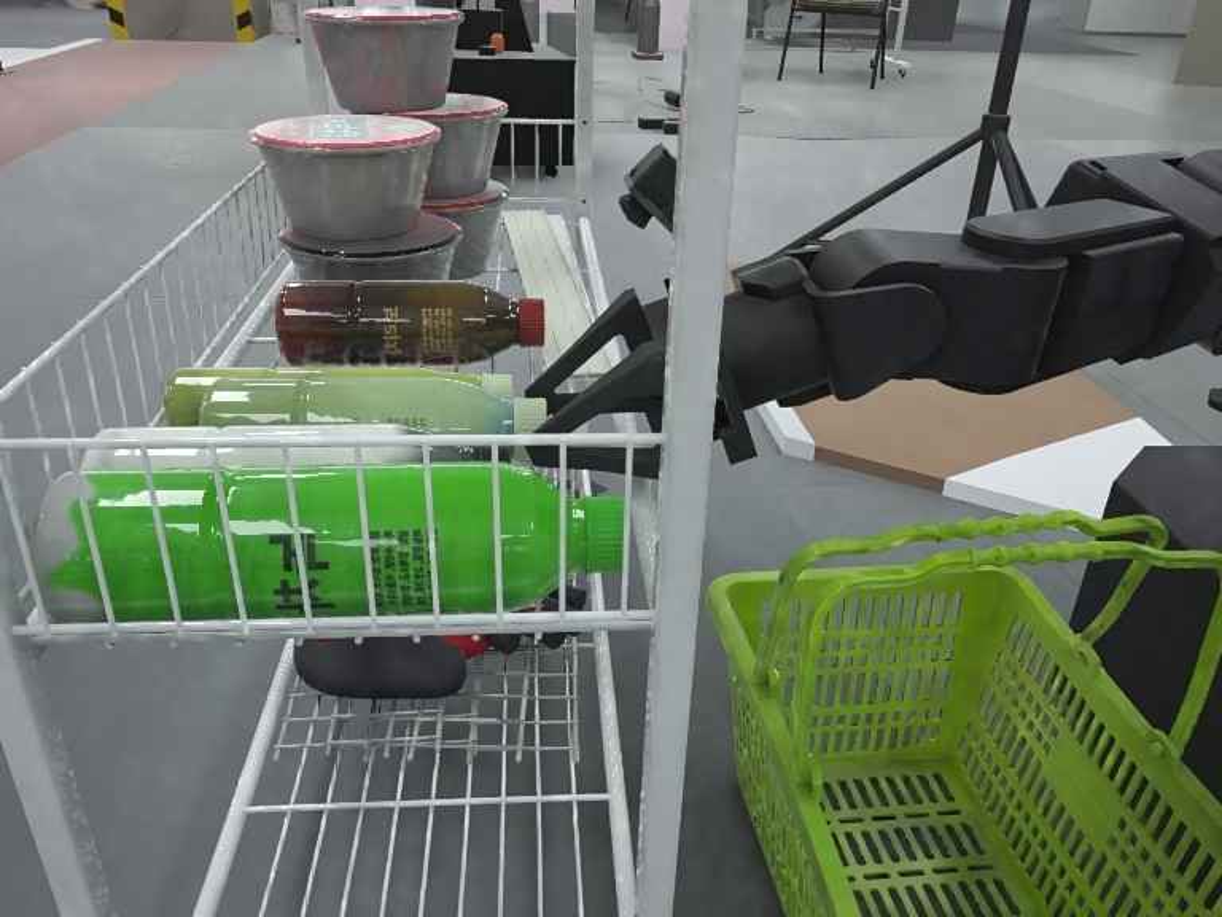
Would you mind estimating how wide the noodle cup at (323,182) is? Use m. No need to be exact. Digits only.
=> 0.10
Between the noodle cup at (323,182) and the white rack at (702,148), which is at greater depth?
=> noodle cup
In this picture, how far from the camera is the green basket? Use m. No need to be exact. Digits only.
=> 0.64
